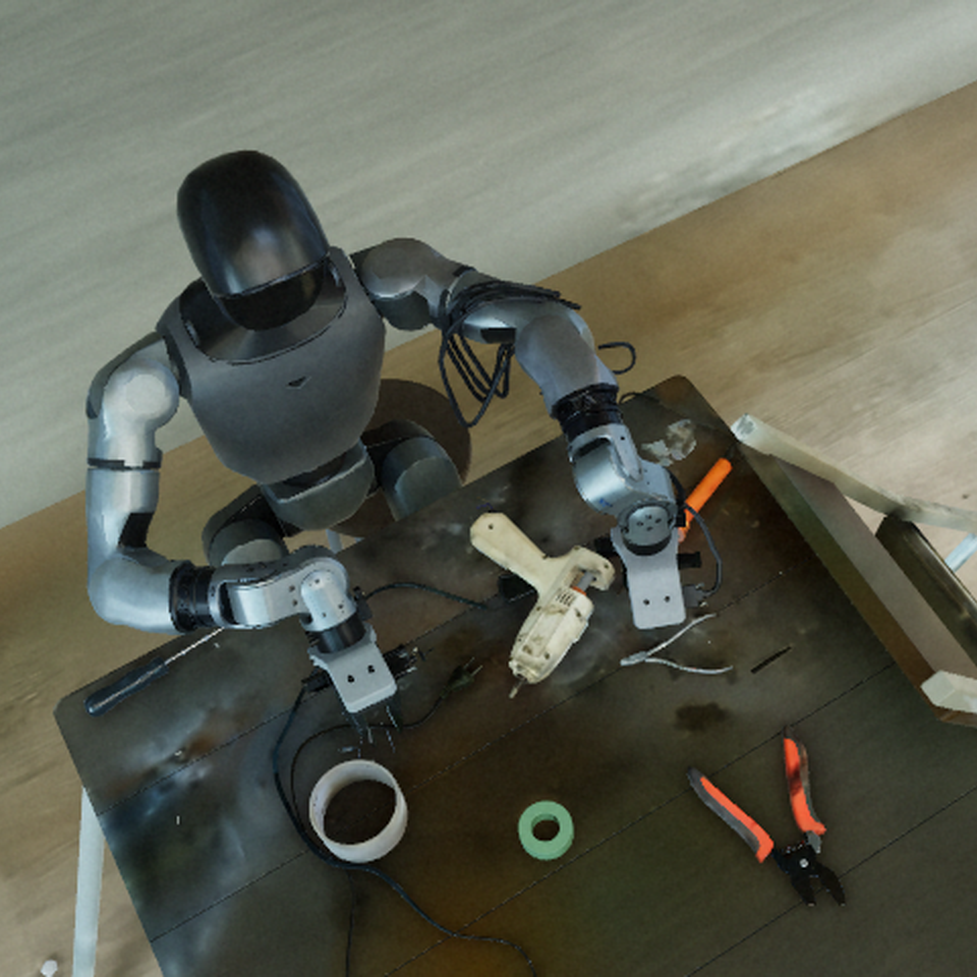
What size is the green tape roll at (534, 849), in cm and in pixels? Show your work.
Real size ≈ 5.5 cm
Opposite edges: (546, 800), (546, 858)
Size in the image = 858 - 800 = 58 px
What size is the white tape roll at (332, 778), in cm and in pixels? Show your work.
Real size ≈ 9.6 cm
Opposite edges: (336, 766), (381, 856)
Size in the image = sqrt((381 - 336)^2 + (856 - 766)^2) = 101 px
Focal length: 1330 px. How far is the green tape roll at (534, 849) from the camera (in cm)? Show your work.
Depth = focal length * real size / size in the image = 1330 * 5.5 / 58 = 126.1 cm
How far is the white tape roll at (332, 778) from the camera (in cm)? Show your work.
Depth = focal length * real size / size in the image = 1330 * 9.6 / 101 = 126.4 cm
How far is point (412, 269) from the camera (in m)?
1.295
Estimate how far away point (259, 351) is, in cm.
126.5
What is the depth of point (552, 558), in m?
1.421
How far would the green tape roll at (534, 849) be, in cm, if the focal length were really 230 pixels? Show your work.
Depth = focal length * real size / size in the image = 230 * 5.5 / 58 = 21.8 cm
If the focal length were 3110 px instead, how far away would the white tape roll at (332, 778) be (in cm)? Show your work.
Depth = focal length * real size / size in the image = 3110 * 9.6 / 101 = 295.6 cm
